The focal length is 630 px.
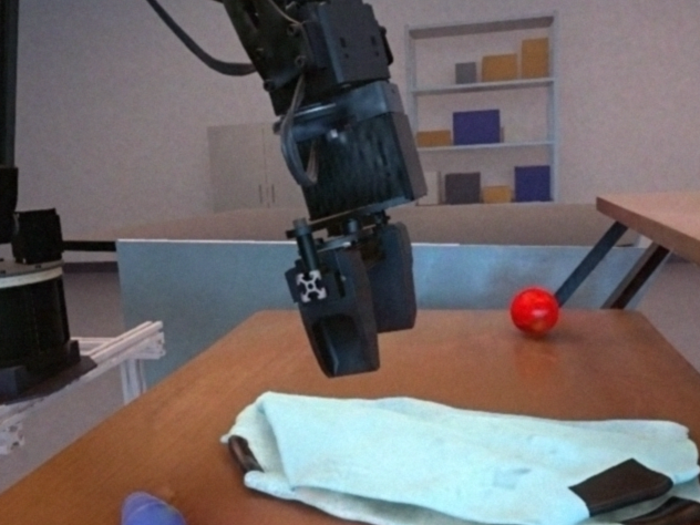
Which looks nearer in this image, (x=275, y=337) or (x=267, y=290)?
(x=275, y=337)

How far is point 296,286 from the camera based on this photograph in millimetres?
242

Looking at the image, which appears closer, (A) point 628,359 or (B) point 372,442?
(B) point 372,442

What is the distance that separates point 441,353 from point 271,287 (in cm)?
47.4

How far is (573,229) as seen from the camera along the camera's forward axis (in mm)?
960

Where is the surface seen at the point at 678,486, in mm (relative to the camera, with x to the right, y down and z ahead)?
(166, 114, 320)

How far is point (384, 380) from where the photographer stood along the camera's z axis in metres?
0.512

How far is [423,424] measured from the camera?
37.2 cm

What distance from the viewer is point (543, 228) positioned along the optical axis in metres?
0.993

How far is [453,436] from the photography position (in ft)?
1.174

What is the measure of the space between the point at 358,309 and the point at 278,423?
17.8 centimetres

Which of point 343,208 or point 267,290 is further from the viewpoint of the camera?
point 267,290

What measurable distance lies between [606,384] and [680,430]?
99 millimetres

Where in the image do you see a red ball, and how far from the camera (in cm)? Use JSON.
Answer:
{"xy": [531, 314], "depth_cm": 59.4}

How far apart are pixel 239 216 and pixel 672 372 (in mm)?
1189

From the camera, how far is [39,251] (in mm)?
555

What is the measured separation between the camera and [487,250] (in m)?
0.831

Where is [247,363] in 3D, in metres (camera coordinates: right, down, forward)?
(-0.093, 0.092, 0.574)
